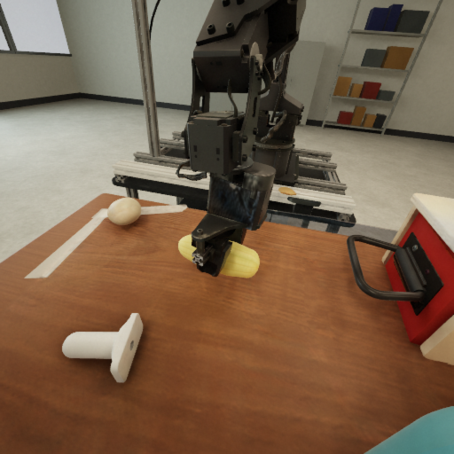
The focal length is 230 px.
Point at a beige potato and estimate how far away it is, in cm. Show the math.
Pixel: (119, 207)
Endpoints: (107, 211), (140, 211)
Size in pixels = 140 − 107 = 33 px
Real size ≈ 4.5 cm
Distance from the camera = focal length × real size / size in pixels = 230 × 4.5 / 33 = 31.4 cm
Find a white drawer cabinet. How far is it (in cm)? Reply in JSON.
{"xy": [430, 205], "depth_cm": 24.1}
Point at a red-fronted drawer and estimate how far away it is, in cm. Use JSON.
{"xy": [427, 271], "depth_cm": 21.9}
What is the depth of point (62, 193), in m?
1.685
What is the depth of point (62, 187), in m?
1.759
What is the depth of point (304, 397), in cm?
17.9
